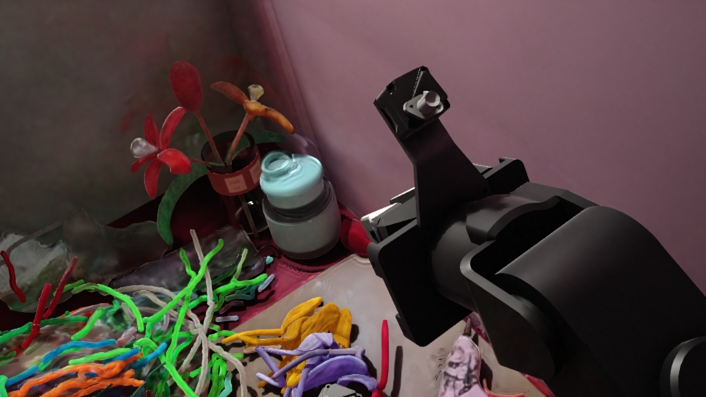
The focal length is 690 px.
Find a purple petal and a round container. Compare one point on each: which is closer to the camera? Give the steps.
Purple petal: at (349, 367), depth ~ 62.9 cm
Round container: at (322, 222), depth ~ 73.6 cm
Depths: 62.9 < 73.6
Answer: purple petal
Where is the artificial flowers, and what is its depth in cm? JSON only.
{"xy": [183, 81], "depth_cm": 68.9}
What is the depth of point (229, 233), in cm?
79.9
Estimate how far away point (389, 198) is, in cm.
69.1
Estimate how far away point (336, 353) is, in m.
0.630
